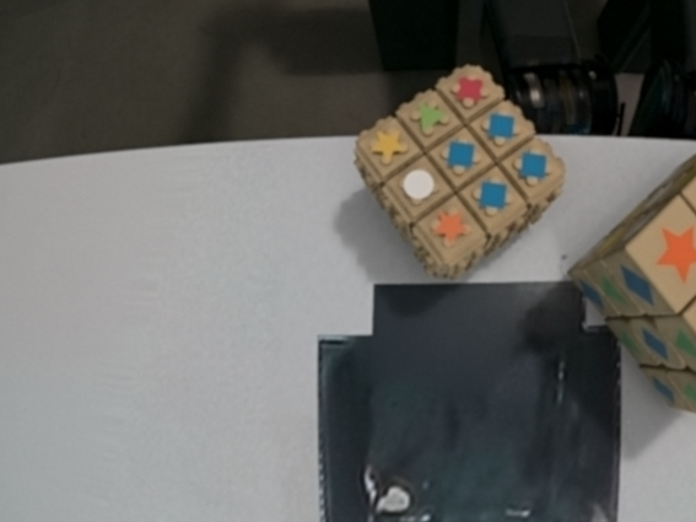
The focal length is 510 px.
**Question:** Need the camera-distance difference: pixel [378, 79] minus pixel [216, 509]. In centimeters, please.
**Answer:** About 82.1 cm.

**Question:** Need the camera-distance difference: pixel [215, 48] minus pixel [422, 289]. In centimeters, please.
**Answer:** About 91.2 cm.

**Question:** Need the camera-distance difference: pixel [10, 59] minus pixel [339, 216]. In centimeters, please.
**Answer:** About 104.9 cm.

